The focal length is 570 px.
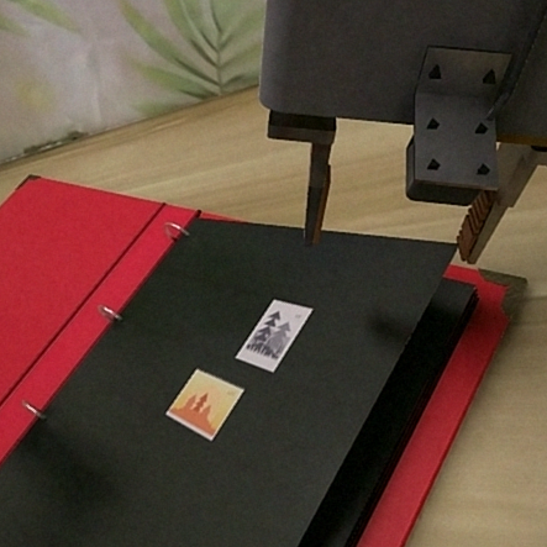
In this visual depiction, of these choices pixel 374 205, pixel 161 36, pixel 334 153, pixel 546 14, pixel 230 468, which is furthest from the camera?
pixel 161 36

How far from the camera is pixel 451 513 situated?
10.30 inches

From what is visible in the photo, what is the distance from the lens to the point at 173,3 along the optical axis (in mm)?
509

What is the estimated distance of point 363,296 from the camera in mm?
294

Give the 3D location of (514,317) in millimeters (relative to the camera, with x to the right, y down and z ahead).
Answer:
(124, 22, 307)

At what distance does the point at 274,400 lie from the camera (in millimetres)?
279

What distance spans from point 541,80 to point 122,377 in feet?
0.897

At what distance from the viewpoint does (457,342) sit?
30.4cm

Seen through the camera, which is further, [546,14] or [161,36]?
[161,36]

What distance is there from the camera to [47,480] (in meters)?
0.324

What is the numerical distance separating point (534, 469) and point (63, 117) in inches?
23.82

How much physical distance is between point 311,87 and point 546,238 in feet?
0.629

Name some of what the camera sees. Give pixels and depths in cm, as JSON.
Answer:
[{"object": "photo album", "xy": [193, 392], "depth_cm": 31.1}]

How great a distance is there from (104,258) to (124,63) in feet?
0.755

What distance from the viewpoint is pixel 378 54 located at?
0.194m

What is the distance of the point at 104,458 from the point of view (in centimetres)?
31.2

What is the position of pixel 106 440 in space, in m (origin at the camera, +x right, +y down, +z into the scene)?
(-0.096, 0.094, 0.321)

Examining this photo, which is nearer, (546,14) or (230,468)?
(546,14)
